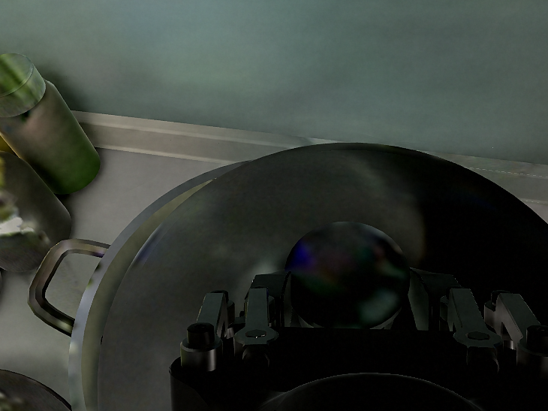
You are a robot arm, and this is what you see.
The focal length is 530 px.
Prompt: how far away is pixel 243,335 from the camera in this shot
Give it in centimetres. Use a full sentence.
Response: Pixel 243,335 appears at a camera distance of 12.9 cm.

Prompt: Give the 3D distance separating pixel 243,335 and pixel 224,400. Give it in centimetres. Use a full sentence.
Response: Taking depth into account, pixel 243,335 and pixel 224,400 are 1.9 cm apart.

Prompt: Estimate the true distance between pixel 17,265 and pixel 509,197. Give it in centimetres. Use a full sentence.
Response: A straight line from pixel 17,265 to pixel 509,197 would be 52.2 cm long.

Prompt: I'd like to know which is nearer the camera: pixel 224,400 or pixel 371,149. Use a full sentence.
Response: Of pixel 224,400 and pixel 371,149, the shallower in depth is pixel 224,400.

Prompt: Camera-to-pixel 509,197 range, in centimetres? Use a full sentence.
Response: In this image, the depth of pixel 509,197 is roughly 29.5 cm.

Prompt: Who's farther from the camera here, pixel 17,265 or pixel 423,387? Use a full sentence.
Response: Looking at pixel 17,265 and pixel 423,387, the one further back is pixel 17,265.

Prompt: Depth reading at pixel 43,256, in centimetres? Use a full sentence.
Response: Along the camera's viewing axis, pixel 43,256 is 60.4 cm out.

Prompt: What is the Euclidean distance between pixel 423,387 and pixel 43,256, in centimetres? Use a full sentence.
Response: As the crow flies, pixel 423,387 to pixel 43,256 is 58.8 cm.

